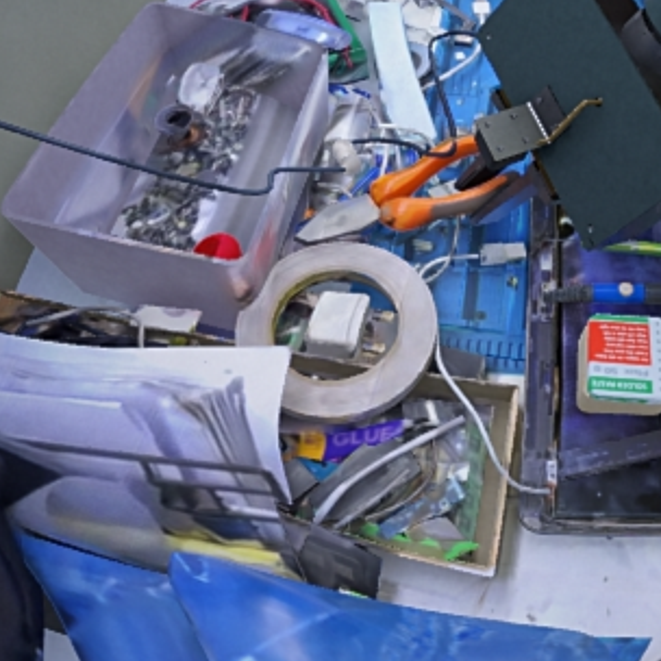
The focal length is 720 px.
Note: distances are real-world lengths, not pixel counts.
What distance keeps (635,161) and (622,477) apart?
182 mm

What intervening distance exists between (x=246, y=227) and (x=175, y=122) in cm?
9.9

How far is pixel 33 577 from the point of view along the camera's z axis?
1.216ft

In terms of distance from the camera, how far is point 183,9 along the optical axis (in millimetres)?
514

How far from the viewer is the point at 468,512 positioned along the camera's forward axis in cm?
39.4

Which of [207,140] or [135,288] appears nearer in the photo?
[135,288]

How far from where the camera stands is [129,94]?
0.534 meters

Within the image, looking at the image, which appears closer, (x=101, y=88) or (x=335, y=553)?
(x=335, y=553)

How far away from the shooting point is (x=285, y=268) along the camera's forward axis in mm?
460

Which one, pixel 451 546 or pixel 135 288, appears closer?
pixel 451 546

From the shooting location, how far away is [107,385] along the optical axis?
38.6 centimetres

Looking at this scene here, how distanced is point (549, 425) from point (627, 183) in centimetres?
15.4

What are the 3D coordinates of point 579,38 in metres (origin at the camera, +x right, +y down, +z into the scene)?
(0.127, -0.150, 0.331)

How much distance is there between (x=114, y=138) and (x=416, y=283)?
0.268m

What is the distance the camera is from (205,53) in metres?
0.540

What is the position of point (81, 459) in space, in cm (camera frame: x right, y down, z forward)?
(-13.7, 7.4, 37.9)

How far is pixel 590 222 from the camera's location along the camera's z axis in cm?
35.8
